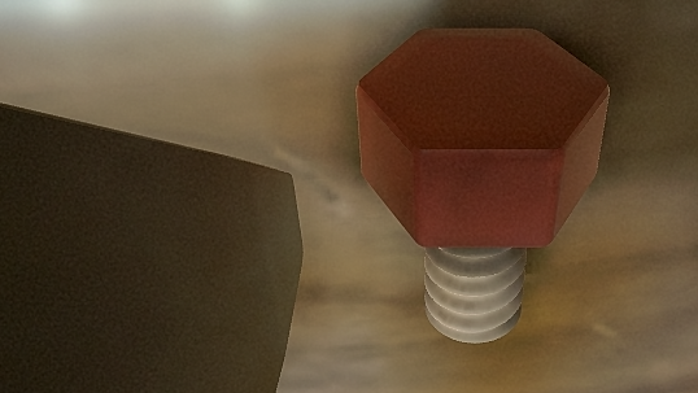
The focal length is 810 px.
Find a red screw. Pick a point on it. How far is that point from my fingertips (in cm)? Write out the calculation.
Where the fingertips would meet: at (508, 210), depth: about 8.5 cm
Red screw: at (436, 144), depth: about 7.1 cm
Ahead = object depth - fingertip depth = 7.1 - 8.5 = -1.4 cm
Right of the fingertips: about -0.7 cm
Down from the fingertips: about -0.7 cm
Straight-line distance = sqrt(ahead^2 + right^2 + down^2) = sqrt((-1.4)^2 + (-0.7)^2 + (-0.7)^2) = 1.7 cm
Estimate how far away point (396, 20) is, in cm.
9.1
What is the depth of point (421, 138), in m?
0.072
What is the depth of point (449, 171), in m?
0.072
